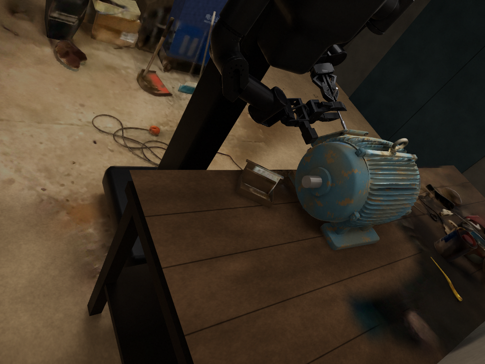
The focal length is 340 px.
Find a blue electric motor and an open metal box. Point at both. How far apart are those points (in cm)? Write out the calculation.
Blue electric motor: at (337, 181), depth ≈ 102.0 cm
Open metal box: at (254, 182), depth ≈ 113.8 cm
Offset in the image plane ≈ 24.8 cm
Depth offset = 113.8 - 102.0 = 11.8 cm
Distance = √(offset in the image plane² + depth offset²) = √(24.8² + 11.8²) = 27.5 cm
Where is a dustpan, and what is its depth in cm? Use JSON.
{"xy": [151, 85], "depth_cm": 276.1}
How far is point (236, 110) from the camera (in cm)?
137.3
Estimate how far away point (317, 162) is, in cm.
108.2
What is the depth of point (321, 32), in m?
0.960
